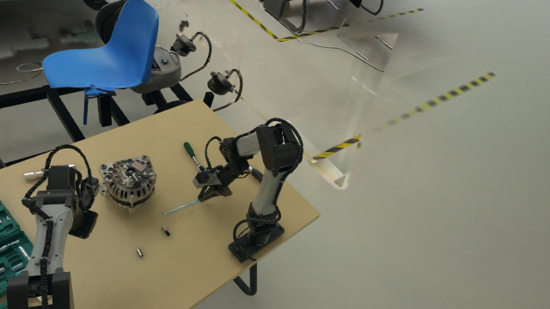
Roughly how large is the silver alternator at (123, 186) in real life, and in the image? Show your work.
Real size ≈ 18.3 cm
Endpoints: (100, 192), (156, 180)
Apparent size = √((156 - 100)² + (192 - 180)²) = 57 px
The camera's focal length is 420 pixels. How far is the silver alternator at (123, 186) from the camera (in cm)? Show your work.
Distance from the camera = focal length × real size / apparent size = 420 × 18.3 / 57 = 134.8 cm
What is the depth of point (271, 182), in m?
1.172
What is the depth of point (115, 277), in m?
1.209
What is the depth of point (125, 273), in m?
1.224
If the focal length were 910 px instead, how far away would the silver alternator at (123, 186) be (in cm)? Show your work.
Distance from the camera = focal length × real size / apparent size = 910 × 18.3 / 57 = 292.2 cm
